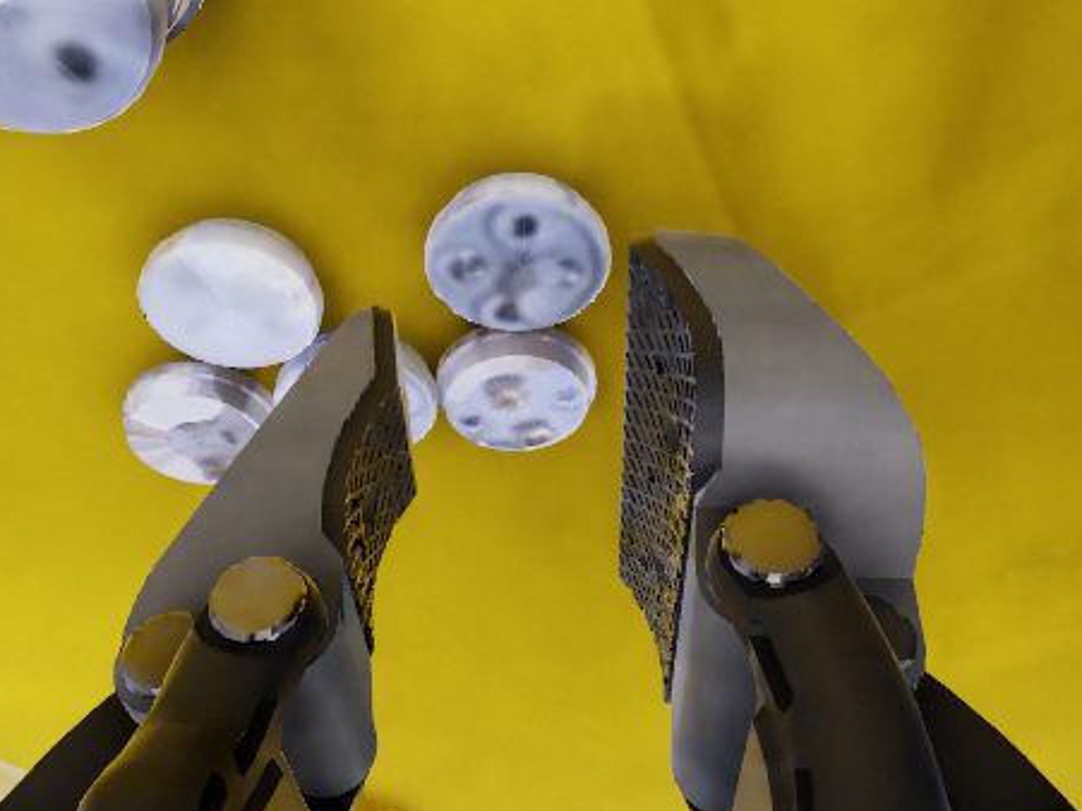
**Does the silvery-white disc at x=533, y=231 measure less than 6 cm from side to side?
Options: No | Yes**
Yes

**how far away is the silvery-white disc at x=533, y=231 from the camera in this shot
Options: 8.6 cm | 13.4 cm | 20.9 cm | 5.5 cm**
13.4 cm

